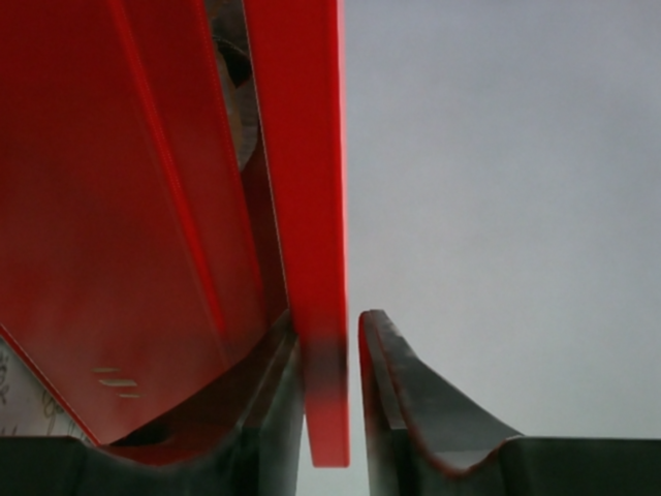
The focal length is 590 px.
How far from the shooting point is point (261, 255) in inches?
10.00

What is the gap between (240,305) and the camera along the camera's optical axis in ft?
0.41

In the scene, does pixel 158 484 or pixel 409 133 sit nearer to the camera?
pixel 158 484

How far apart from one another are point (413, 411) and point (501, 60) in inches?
20.82

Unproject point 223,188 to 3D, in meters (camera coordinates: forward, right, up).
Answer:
(0.098, -0.018, 0.010)

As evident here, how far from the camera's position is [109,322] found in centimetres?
13.1

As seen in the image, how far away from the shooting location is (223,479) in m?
0.07

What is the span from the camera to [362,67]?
55.8cm

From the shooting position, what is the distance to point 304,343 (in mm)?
128

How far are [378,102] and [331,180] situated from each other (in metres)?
0.47

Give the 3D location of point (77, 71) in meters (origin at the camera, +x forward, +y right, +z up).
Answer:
(0.081, -0.035, 0.024)

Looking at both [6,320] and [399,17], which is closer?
[6,320]

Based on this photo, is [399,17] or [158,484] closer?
[158,484]

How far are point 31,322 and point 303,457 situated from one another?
330 mm

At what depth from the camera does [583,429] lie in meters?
0.43

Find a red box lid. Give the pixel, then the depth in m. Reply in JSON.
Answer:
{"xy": [300, 193], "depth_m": 0.095}

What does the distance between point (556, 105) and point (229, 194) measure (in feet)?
1.63

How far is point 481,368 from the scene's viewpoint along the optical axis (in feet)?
1.47
